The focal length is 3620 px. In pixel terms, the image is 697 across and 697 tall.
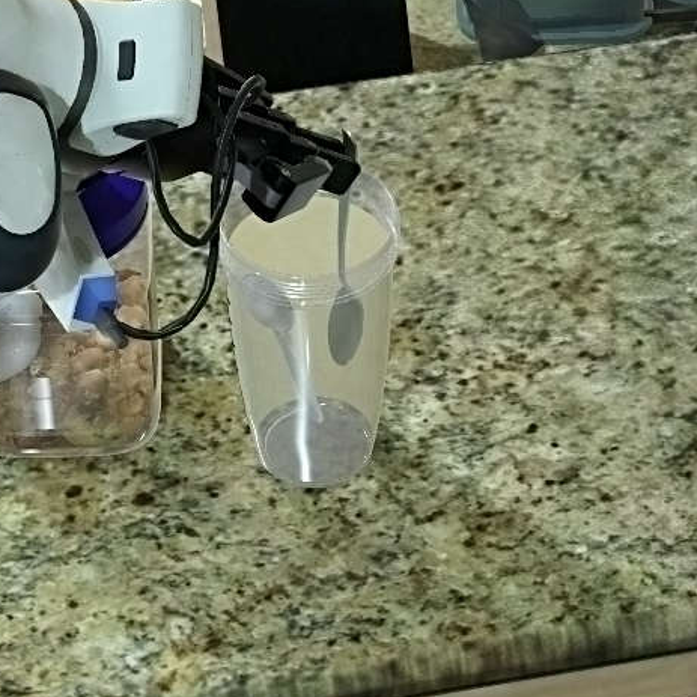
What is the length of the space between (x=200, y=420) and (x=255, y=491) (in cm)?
6.7

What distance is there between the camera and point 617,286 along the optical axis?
2.25 metres

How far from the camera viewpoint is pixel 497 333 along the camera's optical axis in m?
2.22

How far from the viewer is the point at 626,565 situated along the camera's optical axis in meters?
2.08

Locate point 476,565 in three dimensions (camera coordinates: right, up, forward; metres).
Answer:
(0.074, -0.125, 2.086)

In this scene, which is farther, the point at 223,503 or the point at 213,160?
the point at 223,503

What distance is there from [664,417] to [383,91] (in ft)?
1.12

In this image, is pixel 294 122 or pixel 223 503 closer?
pixel 294 122

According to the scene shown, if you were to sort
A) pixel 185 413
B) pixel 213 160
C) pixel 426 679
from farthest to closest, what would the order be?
pixel 185 413, pixel 426 679, pixel 213 160

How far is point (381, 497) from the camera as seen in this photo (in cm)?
212.4

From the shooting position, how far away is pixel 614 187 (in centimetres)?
231.0

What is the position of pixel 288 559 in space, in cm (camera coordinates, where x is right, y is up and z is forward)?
(-3.5, -12.1, 209.1)

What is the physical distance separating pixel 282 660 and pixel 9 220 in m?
0.39

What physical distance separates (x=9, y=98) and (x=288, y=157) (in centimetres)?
26.3

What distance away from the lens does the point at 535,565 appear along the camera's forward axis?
2.08m

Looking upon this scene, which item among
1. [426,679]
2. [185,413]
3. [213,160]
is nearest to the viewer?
[213,160]

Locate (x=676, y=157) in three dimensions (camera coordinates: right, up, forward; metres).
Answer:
(0.211, 0.123, 2.330)

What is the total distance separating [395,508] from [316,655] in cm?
12.0

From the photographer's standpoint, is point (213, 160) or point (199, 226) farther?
point (199, 226)

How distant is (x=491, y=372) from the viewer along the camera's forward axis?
7.202ft

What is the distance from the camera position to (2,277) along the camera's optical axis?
1757 millimetres

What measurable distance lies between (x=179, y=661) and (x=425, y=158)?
442mm

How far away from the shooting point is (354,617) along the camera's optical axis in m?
2.06
